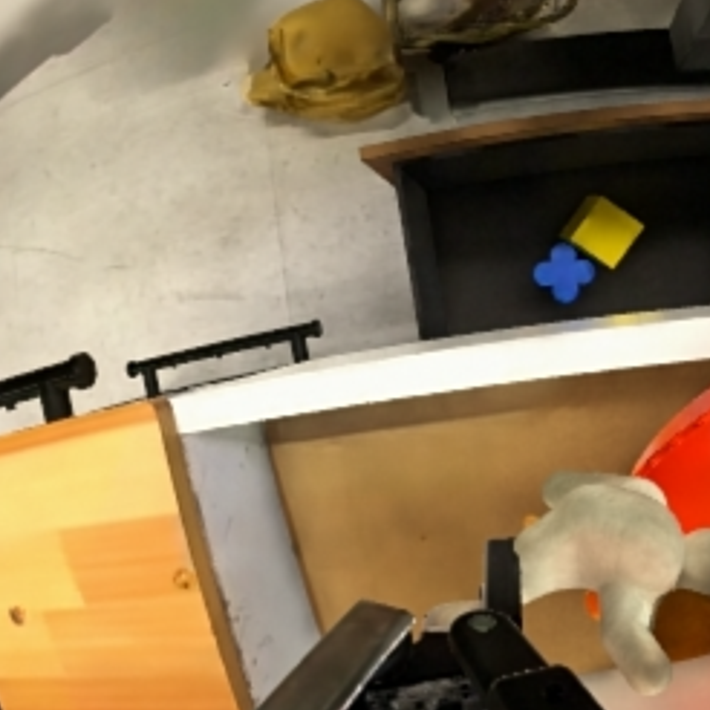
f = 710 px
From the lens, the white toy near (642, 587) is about 0.134 meters away.
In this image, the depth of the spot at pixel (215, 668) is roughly 0.232 meters.
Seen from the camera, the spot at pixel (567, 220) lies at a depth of 0.532 meters.
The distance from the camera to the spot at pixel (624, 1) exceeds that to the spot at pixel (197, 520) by 0.458 meters.
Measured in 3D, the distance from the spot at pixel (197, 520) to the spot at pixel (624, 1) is 0.735 meters.
